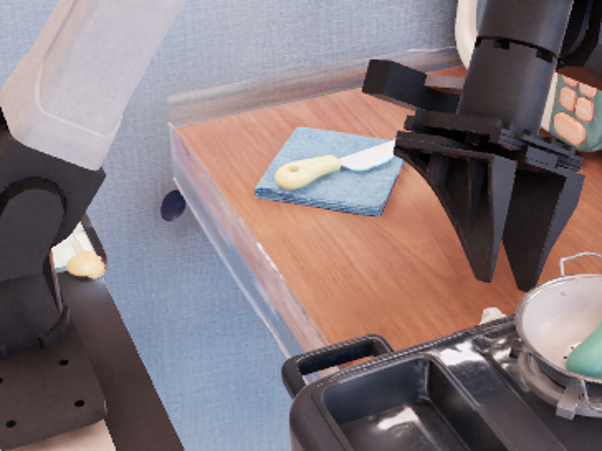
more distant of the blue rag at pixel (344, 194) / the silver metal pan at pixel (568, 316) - The blue rag
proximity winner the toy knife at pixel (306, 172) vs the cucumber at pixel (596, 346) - The cucumber
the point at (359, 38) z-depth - 1073mm
